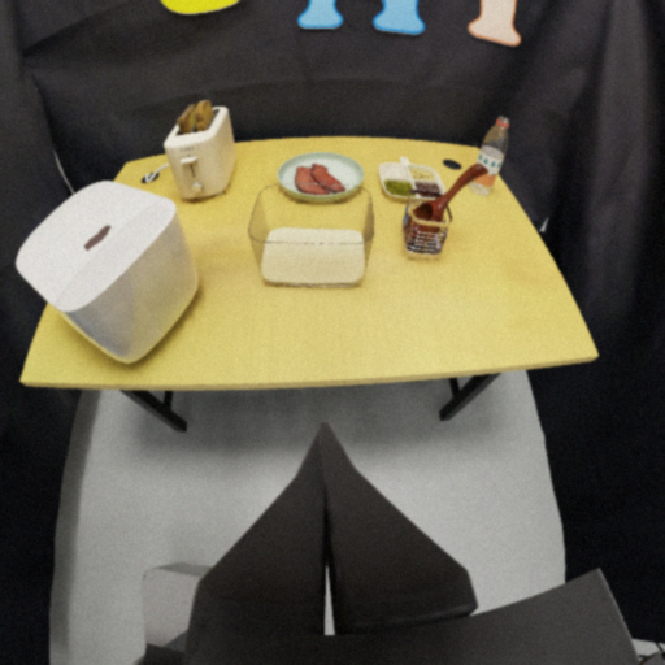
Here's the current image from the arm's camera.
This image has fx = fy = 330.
Looking through the camera, the brown wooden spoon @ x=429, y=211 is about 615 mm away.
The light green plate @ x=344, y=164 is farther from the camera than the clear box @ x=295, y=268 by 252 mm.
Measured from the camera, the farther of the silver wire basket @ x=414, y=251 and the white rice cooker @ x=137, y=255 is the silver wire basket.
The scene depth at the toaster @ x=209, y=150 is 616 mm.
